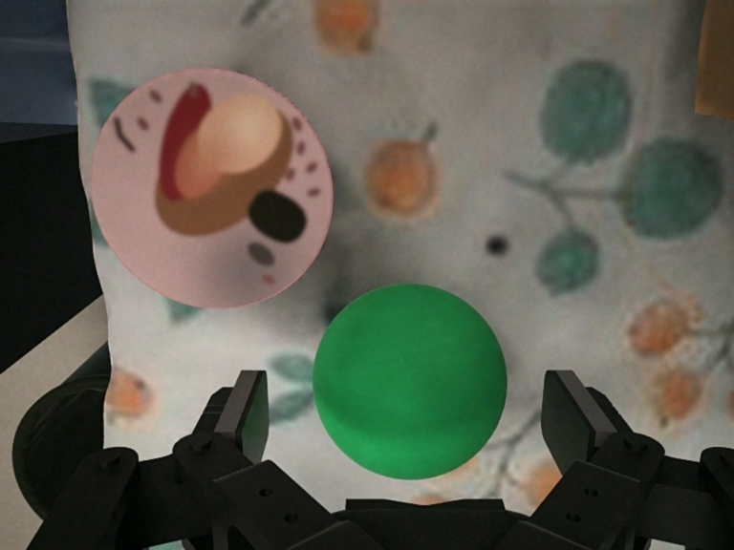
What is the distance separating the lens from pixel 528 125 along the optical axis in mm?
205

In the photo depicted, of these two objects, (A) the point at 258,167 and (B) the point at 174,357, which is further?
(B) the point at 174,357

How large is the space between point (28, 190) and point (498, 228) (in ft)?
1.12

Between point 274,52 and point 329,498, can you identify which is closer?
point 274,52

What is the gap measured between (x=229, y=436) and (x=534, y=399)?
127 mm

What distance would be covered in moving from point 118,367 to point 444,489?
0.13 meters

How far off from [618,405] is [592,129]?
10.2cm

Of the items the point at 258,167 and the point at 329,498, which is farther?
the point at 329,498

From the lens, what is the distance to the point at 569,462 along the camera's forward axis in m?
0.16

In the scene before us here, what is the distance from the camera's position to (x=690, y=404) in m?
0.23

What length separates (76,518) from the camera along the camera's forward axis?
11.6 cm

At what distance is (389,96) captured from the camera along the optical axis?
0.20m

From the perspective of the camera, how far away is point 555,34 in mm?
197

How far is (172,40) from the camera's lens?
0.648ft

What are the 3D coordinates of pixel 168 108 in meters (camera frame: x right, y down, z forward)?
(-0.048, -0.041, 0.154)

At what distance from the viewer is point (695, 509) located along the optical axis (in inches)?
5.26

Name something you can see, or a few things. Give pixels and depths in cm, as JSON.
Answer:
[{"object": "pink round container", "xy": [205, 206], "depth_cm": 16.0}, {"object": "green round ball", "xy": [415, 420], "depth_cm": 16.9}]

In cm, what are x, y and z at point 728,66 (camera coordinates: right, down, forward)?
(9.3, -5.4, 16.2)
